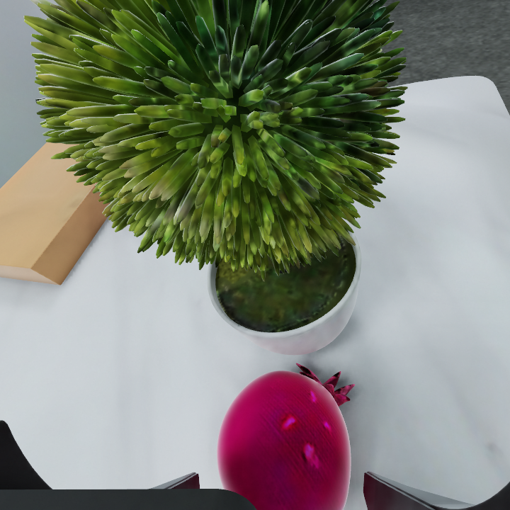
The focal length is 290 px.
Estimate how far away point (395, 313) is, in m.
0.227
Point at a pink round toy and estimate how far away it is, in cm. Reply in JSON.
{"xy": [305, 457], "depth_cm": 13.2}
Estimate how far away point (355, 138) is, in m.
0.075
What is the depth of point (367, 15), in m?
0.076
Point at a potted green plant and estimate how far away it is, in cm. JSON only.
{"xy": [244, 102], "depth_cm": 6.8}
